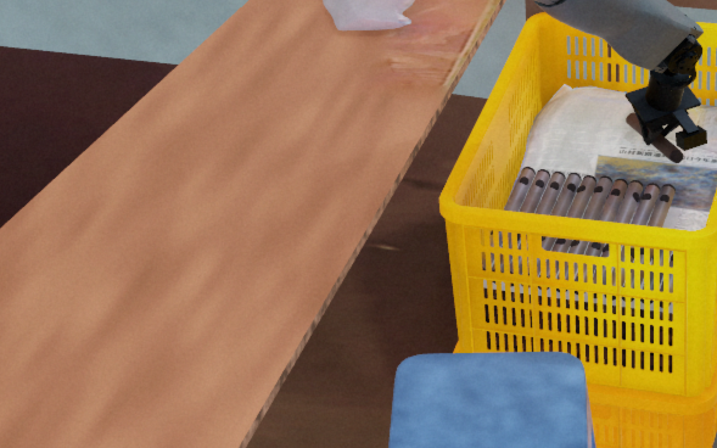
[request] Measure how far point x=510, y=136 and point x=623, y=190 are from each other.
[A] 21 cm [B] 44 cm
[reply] A
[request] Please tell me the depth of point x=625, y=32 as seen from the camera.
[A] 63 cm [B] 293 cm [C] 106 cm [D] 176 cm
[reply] B
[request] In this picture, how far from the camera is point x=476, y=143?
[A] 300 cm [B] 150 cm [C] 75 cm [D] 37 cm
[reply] A
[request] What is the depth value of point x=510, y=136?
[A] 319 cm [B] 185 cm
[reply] A
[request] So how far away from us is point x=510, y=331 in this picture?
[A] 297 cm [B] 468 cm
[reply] A
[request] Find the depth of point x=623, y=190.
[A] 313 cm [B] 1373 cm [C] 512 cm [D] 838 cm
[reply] A
